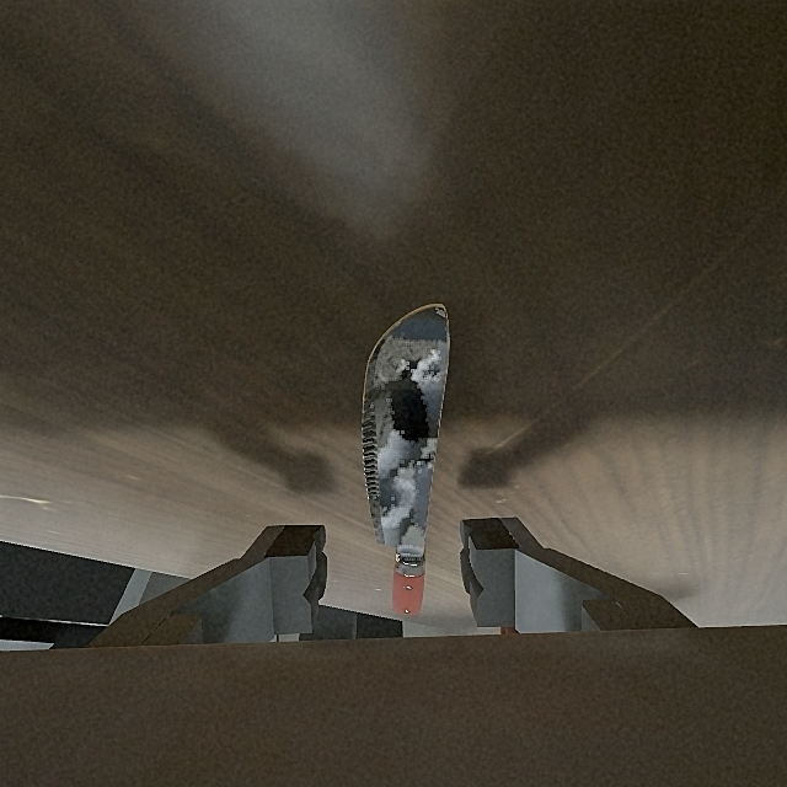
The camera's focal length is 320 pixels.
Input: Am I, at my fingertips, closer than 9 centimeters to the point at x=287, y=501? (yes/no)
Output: Yes
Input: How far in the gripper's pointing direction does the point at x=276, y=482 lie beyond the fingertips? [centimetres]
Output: Roughly 0.7 centimeters ahead of the tips.
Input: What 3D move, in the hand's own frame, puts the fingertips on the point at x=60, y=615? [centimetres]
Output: Move 29.4 centimeters left, 17.0 centimeters down and 18.2 centimeters forward.
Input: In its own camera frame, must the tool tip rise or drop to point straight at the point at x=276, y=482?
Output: Up, toward the point at x=276, y=482.
